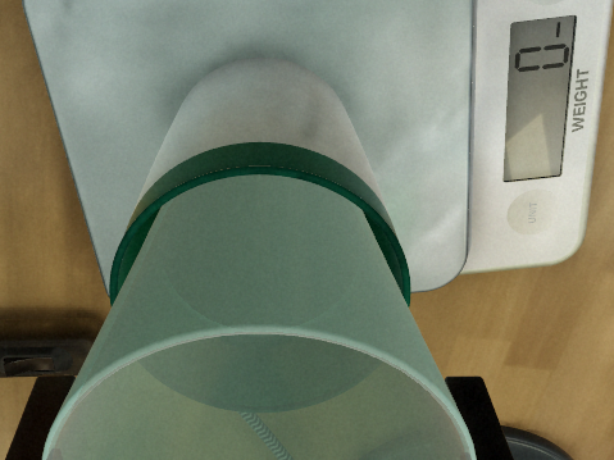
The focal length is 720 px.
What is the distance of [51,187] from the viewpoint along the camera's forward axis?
29.9 cm

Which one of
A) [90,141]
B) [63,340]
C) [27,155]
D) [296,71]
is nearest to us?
[296,71]

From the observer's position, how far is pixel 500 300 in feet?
1.116

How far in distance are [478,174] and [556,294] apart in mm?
89

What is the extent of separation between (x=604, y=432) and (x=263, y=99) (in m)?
0.288

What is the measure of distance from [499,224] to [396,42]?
0.092m

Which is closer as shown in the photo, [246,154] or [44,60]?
[246,154]

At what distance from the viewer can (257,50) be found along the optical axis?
24.7 cm

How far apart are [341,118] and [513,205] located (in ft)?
0.346

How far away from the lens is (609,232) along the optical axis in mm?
324

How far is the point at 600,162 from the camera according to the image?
1.002 feet

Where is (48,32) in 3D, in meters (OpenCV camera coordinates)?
(-0.087, -0.067, 0.240)

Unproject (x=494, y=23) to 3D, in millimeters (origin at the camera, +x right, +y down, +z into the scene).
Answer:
(65, -71, 254)

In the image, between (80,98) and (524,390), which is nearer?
(80,98)

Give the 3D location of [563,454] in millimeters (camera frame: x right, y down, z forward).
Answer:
(134, 118, 387)

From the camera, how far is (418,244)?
0.290 m

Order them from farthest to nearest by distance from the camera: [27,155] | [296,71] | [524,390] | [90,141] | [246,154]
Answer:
[524,390] → [27,155] → [90,141] → [296,71] → [246,154]

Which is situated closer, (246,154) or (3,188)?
(246,154)

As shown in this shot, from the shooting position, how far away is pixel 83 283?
0.325m

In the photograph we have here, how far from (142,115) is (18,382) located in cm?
17.4

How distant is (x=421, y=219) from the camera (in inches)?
11.20

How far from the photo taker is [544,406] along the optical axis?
14.83 inches

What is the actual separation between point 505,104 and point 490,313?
113 millimetres
